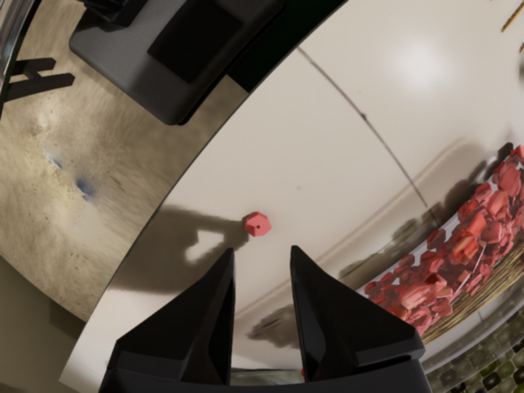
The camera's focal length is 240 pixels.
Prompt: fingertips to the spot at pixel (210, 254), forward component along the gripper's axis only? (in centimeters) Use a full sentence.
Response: The approach-axis offset between the TCP and the spot at pixel (210, 254) is 2.9 cm.

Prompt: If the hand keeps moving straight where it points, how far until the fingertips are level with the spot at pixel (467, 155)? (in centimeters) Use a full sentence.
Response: The along-axis distance from the fingertips to the spot at pixel (467, 155) works out to 2.9 cm.

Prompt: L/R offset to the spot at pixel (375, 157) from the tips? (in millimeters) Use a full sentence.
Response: Laterally, the spot at pixel (375, 157) lies away from the gripper tips by 64 mm right.

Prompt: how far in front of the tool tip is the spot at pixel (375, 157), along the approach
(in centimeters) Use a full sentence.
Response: The axial distance from the jaws to the spot at pixel (375, 157) is 2.9 cm.

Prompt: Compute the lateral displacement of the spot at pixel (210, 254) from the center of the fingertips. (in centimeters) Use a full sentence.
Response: The off-center distance of the spot at pixel (210, 254) from the gripper centerline is 3.4 cm left.

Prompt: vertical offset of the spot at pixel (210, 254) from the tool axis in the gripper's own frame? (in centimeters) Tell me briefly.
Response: The gripper should go 2.6 cm down.

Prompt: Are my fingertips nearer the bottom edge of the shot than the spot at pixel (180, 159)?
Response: Yes.

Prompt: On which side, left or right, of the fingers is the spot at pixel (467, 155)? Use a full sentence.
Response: To center on the spot at pixel (467, 155), the arm must translate right.

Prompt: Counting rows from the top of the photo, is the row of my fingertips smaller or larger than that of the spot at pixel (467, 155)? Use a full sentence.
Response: The row number is larger for the fingertips.

